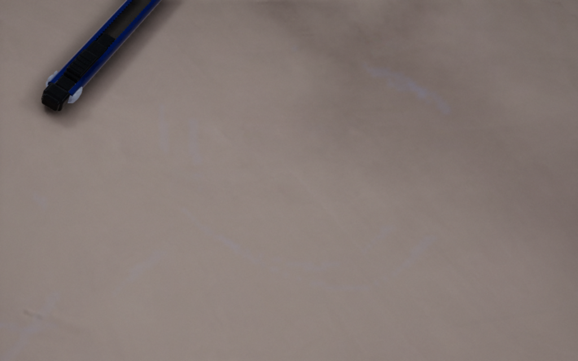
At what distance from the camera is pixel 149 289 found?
0.847 meters

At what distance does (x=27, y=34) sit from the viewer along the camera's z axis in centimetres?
92.3

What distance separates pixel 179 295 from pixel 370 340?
8.9cm

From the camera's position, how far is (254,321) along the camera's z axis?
851 millimetres

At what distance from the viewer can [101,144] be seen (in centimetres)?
89.2

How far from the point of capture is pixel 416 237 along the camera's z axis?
0.905 metres

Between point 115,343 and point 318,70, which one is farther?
point 318,70

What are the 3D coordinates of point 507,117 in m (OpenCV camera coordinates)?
(0.111, -0.032, 0.971)

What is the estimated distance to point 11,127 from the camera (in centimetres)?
88.5

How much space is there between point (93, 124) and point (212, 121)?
0.059m

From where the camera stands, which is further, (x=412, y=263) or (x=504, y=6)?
(x=504, y=6)

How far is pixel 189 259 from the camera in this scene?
2.832ft

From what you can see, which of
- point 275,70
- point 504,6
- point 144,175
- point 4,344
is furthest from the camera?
point 504,6

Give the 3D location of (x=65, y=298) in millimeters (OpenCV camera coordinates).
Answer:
(-98, 51, 833)

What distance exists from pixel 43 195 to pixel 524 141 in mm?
252

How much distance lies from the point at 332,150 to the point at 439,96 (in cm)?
7.5

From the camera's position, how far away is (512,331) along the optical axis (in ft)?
2.901
